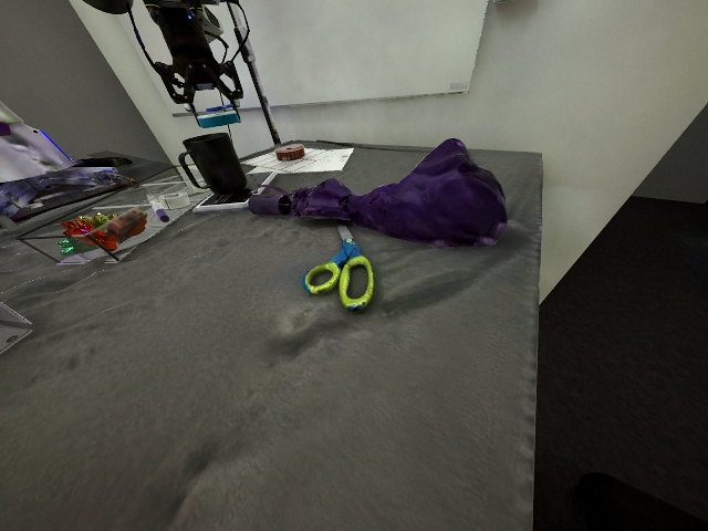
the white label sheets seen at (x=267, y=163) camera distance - 0.67 m.
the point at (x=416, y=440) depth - 0.14 m.
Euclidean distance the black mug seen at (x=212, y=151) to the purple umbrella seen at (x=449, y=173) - 0.42 m.
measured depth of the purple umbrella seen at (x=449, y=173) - 0.25 m.
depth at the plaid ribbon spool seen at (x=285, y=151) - 0.65 m.
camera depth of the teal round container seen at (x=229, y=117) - 0.43 m.
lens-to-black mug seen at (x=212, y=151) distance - 0.39 m.
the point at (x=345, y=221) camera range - 0.35 m.
